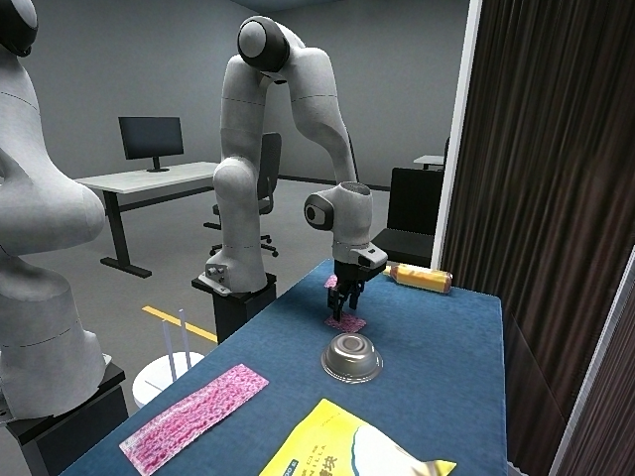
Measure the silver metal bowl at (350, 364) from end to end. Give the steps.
Physical size ≈ 11.4 cm
Edges: (331, 340), (371, 379)
Size in the image = √((371 − 331)² + (379 − 340)²) = 56 px
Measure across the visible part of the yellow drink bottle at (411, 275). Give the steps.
Physical size ≈ 18.7 cm
Edges: (389, 271), (451, 283)
Size in the image = √((451 − 389)² + (283 − 271)²) = 63 px
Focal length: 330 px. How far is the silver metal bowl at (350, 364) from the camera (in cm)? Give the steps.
Distance from the camera = focal length × physical size ÷ size in the image = 330 × 11.4 ÷ 56 = 67.2 cm
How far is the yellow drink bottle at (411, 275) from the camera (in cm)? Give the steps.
Distance from the camera = focal length × physical size ÷ size in the image = 330 × 18.7 ÷ 63 = 98.0 cm
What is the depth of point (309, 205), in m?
0.786
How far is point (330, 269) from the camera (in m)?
1.157
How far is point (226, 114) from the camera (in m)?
0.812
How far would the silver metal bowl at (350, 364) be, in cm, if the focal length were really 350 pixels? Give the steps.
Distance from the camera = focal length × physical size ÷ size in the image = 350 × 11.4 ÷ 56 = 71.2 cm
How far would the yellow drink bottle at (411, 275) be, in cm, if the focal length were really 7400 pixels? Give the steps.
Distance from the camera = focal length × physical size ÷ size in the image = 7400 × 18.7 ÷ 63 = 2196.5 cm
